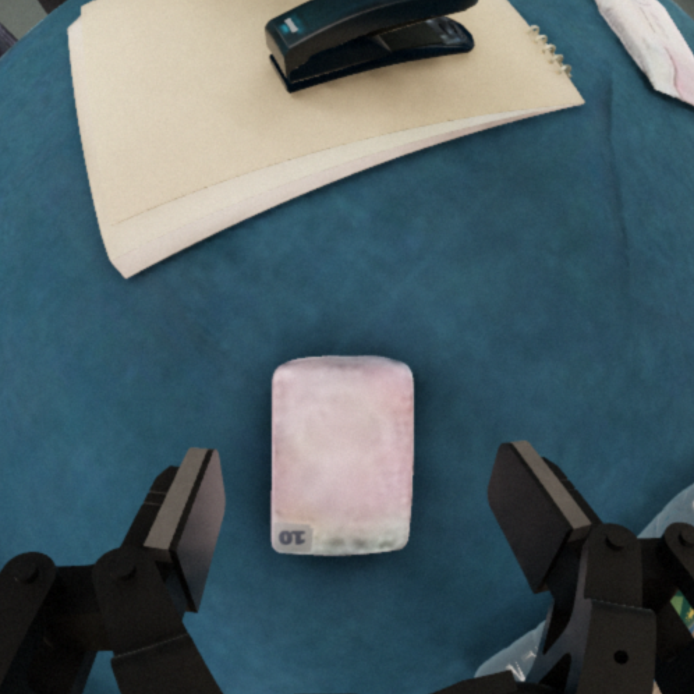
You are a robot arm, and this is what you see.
Question: depth from camera for the point at (218, 213)
Give it in cm. No need to be exact. Leave out the unit.
Answer: 17

Question: How far is the black stapler @ (333, 22) from where the picture was taken? Give it in cm. No need to be exact. Leave out the unit.
Answer: 14

Question: Which of the point at (179, 232) and the point at (315, 505) is at the greater distance from the camera?
Answer: point at (179, 232)

